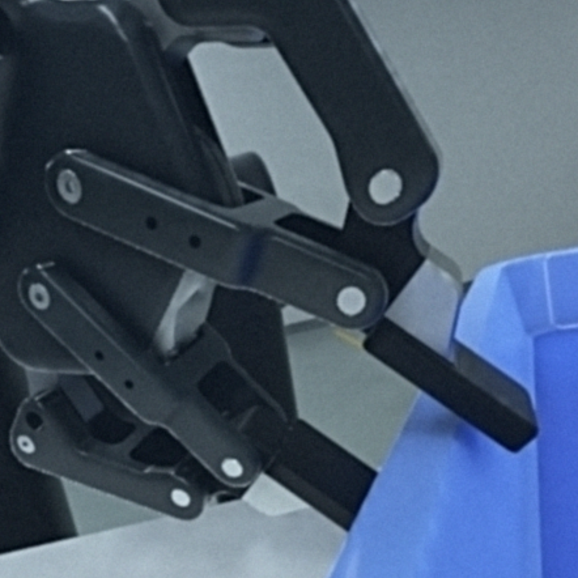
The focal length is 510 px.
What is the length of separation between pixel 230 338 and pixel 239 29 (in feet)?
0.98

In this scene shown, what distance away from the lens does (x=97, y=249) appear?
11.0 centimetres

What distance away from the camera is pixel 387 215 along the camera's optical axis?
0.09 m

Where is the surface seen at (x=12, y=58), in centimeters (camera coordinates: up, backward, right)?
(3.9, -10.5, -5.2)

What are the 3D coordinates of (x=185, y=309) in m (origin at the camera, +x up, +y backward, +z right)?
(-0.007, -0.114, -0.024)

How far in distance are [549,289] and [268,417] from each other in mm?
261

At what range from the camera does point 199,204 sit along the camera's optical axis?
97mm

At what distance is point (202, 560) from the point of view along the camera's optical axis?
146 millimetres

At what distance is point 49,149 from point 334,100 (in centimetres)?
5.7

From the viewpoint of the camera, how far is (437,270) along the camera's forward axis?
9.7 cm

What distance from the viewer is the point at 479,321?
0.20 m

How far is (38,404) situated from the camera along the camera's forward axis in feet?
0.41

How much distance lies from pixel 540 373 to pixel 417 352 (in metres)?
0.18

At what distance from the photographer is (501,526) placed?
10.8 centimetres

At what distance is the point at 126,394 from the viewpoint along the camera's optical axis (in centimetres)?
10.9

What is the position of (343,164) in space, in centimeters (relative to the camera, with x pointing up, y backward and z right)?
(1.8, -9.2, 0.8)
